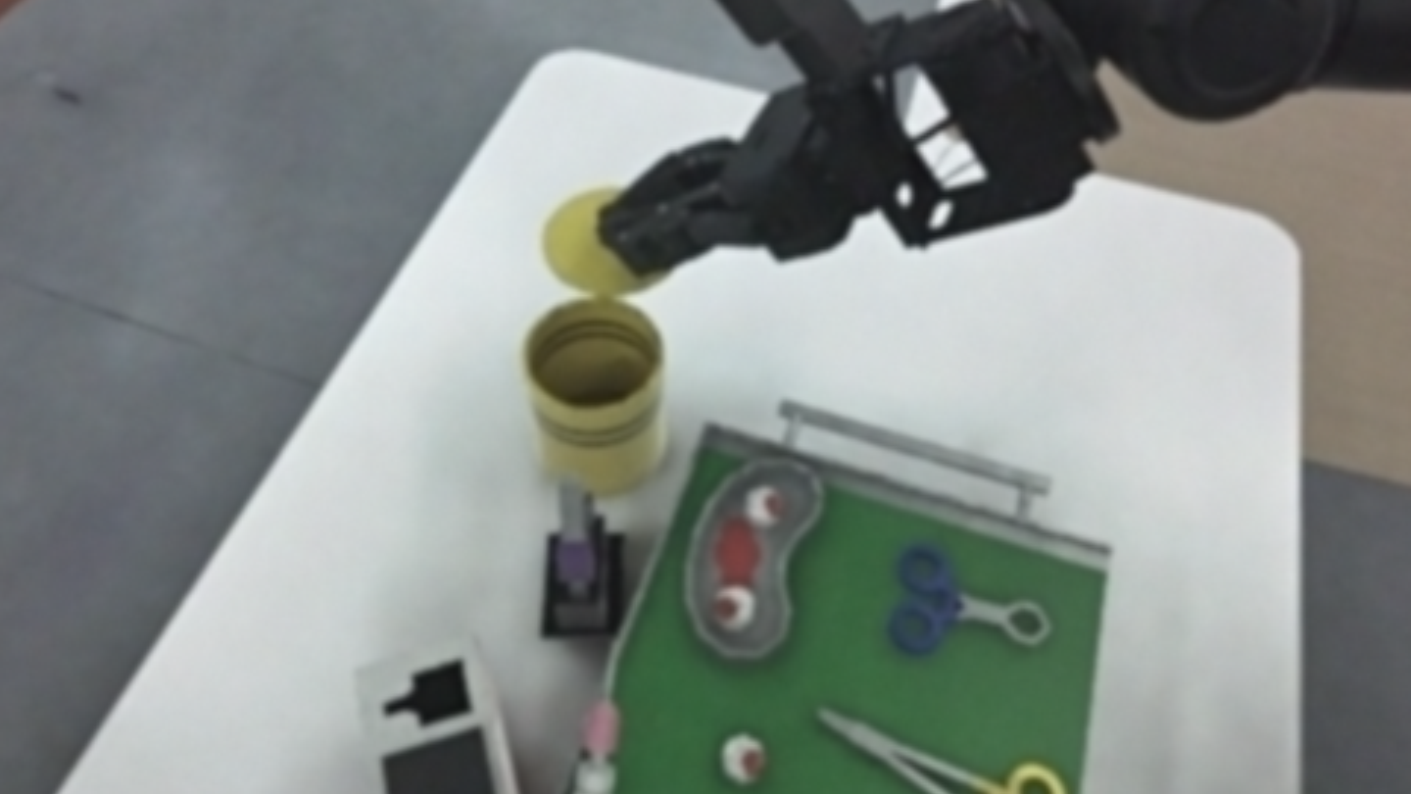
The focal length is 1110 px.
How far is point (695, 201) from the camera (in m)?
0.591
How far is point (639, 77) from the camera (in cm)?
96.2
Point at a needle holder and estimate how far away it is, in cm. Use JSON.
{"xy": [892, 751], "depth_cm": 54.7}
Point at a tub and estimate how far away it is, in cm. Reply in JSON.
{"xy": [592, 372], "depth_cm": 73.8}
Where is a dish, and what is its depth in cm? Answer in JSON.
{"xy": [721, 519], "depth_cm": 62.4}
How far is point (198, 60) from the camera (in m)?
2.161
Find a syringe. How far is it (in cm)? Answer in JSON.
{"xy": [589, 786], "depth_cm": 45.2}
